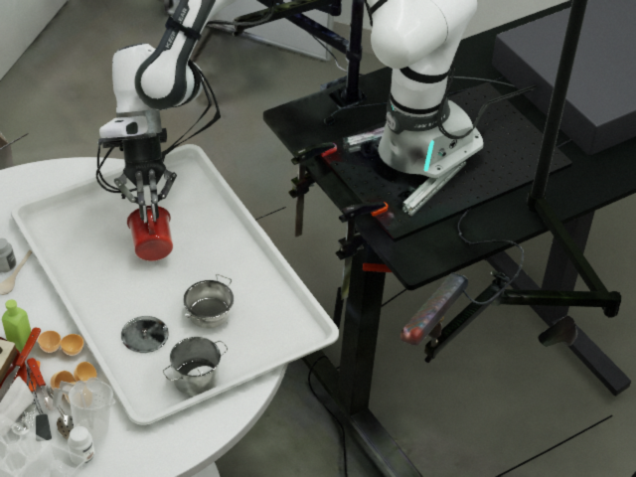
### Before the grasp: does the metal container located at column 215, row 305 fit within a 4cm grip aperture?
[A] No
[B] Yes
A

### How far does the camera sit from the eggshell located at column 71, row 347?
[A] 70cm
[B] 496cm
[C] 135cm
[D] 258cm
D

### Tell me how far into the scene the clear measuring beaker located at column 97, row 417 sits, measured from the camera.
[A] 150cm
[B] 239cm
B

